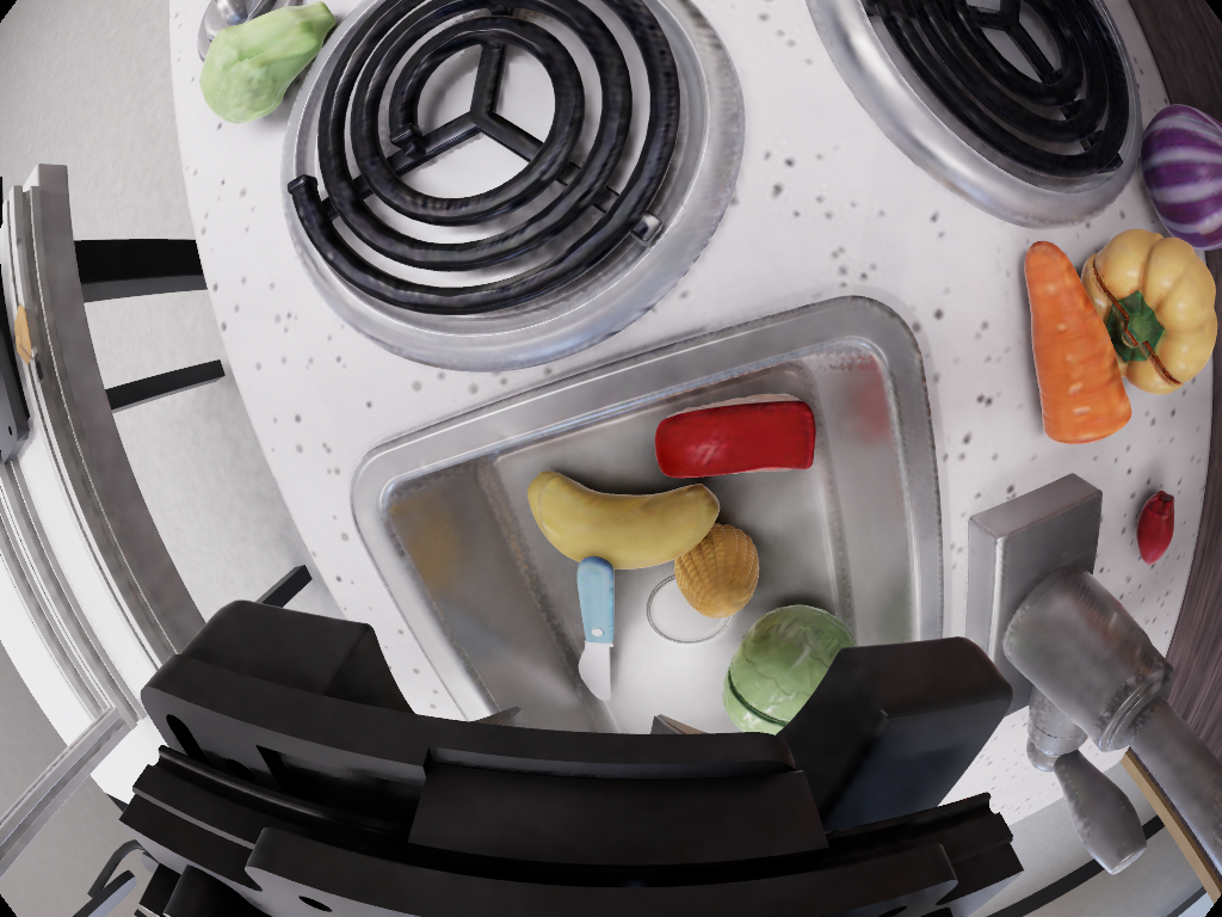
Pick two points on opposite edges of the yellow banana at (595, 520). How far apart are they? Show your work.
Actual span ≈ 6.9 cm
Endpoints: (533, 515), (709, 531)
Span in the image = √((709 − 533)² + (531 − 515)²) = 177 px
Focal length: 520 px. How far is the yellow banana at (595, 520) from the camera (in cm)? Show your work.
Distance = focal length × actual span / span in the image = 520 × 6.9 / 177 = 20.3 cm
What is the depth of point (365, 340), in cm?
14.0
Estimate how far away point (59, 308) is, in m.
0.15
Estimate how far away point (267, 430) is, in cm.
15.1
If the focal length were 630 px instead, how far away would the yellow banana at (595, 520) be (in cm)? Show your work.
Distance = focal length × actual span / span in the image = 630 × 6.9 / 177 = 24.6 cm
